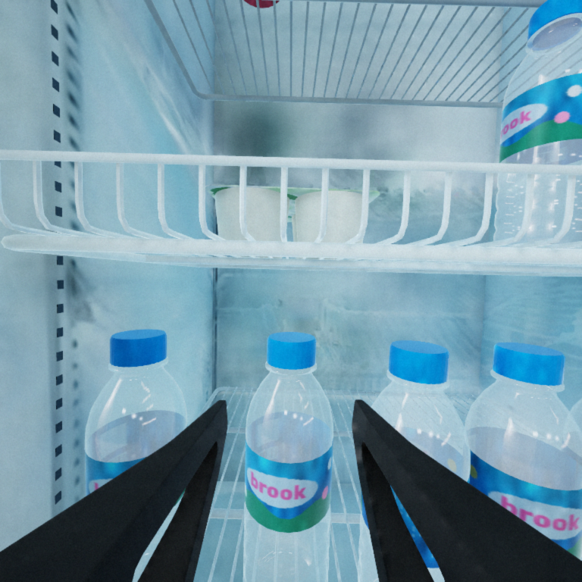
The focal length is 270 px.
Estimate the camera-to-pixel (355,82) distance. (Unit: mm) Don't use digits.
four hundred ninety-eight millimetres
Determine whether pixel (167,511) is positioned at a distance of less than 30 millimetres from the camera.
no
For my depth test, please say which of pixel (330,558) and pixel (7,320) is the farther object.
pixel (330,558)
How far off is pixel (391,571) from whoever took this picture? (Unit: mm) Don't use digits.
seventy-two millimetres
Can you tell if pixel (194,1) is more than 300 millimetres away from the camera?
yes
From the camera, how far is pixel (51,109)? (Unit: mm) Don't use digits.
one hundred sixty-seven millimetres
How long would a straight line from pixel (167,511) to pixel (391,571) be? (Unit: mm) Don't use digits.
sixty-one millimetres
